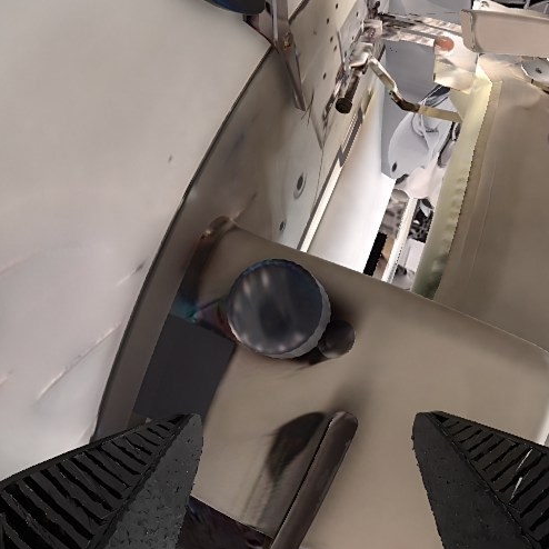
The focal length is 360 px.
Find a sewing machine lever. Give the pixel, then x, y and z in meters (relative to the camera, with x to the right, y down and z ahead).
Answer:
[338,437], at (0.024, 0.064, 0.127)

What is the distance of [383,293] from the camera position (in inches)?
6.04

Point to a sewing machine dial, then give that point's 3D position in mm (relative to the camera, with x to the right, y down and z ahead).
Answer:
(270, 309), at (-2, 13, 136)

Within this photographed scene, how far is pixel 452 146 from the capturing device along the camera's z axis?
3.096ft

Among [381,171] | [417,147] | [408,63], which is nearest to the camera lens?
[408,63]

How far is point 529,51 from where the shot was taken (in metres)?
0.14

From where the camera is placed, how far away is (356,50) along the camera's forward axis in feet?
0.80

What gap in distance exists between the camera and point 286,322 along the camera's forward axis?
0.13 meters

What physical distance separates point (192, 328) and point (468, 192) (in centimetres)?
17.2

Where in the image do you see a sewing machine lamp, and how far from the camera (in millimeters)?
[482, 39], 140 millimeters

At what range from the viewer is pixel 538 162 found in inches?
6.51

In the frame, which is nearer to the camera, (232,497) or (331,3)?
(232,497)

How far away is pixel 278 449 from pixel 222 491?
0.122ft

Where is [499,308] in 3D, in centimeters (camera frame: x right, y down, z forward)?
(11.5, 1.8, 15.7)

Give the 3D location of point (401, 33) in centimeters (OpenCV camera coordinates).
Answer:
(11.7, -23.1, 27.0)

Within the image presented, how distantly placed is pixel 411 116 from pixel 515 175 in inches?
14.81

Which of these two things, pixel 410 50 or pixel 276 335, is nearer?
pixel 276 335

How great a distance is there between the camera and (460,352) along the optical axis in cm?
13.6

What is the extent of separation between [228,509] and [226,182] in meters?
0.16

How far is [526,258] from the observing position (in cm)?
15.8
